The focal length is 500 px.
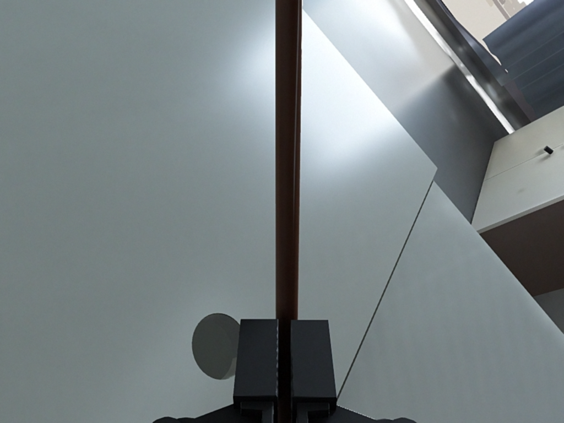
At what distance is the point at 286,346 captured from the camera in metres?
0.110

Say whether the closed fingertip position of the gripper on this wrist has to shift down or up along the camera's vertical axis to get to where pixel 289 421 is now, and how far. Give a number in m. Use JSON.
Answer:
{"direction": "down", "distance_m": 0.017}

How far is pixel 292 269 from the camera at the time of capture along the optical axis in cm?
11.1

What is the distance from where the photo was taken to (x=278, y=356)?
111 mm

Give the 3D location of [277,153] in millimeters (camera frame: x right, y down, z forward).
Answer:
(-1, -13, 112)

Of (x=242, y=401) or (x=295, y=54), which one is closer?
(x=242, y=401)

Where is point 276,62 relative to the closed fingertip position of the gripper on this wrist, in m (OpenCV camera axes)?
(-0.002, -0.062, 0.000)

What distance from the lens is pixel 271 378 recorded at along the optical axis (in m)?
0.093

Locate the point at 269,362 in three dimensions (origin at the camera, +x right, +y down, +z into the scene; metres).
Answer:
(-0.002, 0.029, 0.096)

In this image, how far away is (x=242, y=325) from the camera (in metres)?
0.104

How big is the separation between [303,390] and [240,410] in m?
0.012

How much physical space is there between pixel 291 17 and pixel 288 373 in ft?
0.258

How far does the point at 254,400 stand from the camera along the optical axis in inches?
3.54

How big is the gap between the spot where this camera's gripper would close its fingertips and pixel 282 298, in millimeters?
10

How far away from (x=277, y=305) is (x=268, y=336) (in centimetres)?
1.1

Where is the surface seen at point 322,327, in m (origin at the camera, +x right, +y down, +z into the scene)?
(0.008, 0.024, 0.103)

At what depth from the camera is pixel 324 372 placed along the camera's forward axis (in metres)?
0.094

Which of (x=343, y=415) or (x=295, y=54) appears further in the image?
(x=295, y=54)

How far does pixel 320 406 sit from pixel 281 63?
0.072 meters

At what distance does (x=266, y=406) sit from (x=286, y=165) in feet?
0.164

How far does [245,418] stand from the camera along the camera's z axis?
0.294 feet

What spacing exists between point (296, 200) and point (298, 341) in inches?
1.20

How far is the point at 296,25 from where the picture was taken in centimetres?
11.3
